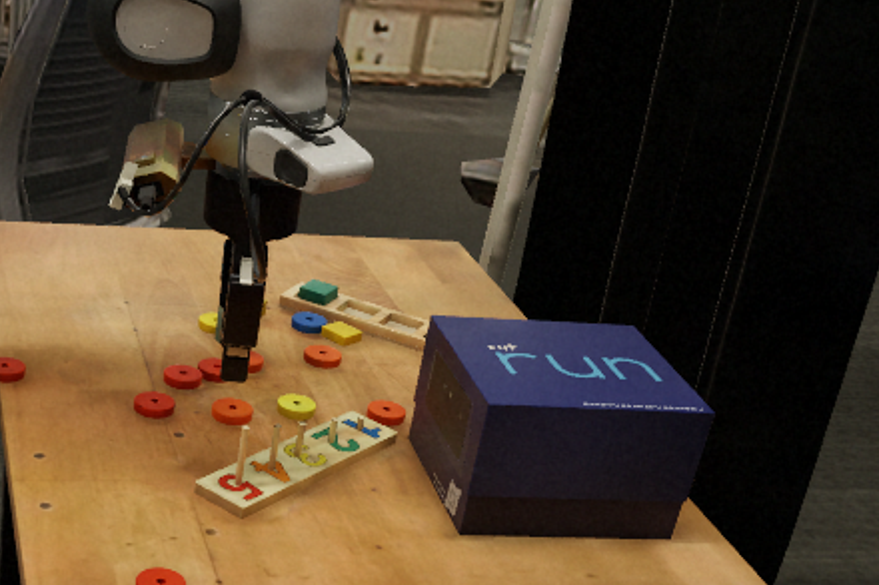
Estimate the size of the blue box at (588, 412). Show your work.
Actual size: about 25.1 cm
Endpoints: (415, 403), (712, 419)
Size in the image = sqrt((712 - 415)^2 + (419 - 403)^2) = 297 px
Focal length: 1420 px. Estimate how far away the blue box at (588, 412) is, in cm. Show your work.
Distance = focal length * actual size / size in the image = 1420 * 25.1 / 297 = 120.0 cm
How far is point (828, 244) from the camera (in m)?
1.224
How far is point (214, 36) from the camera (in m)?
0.997
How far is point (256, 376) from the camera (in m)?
1.376
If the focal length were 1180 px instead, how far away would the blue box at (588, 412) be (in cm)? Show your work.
Distance = focal length * actual size / size in the image = 1180 * 25.1 / 297 = 99.7 cm
